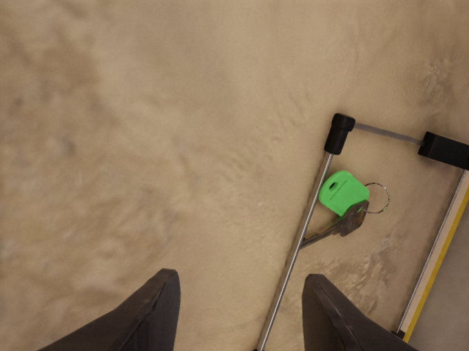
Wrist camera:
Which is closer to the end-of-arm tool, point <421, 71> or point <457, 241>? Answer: Point <421, 71>.
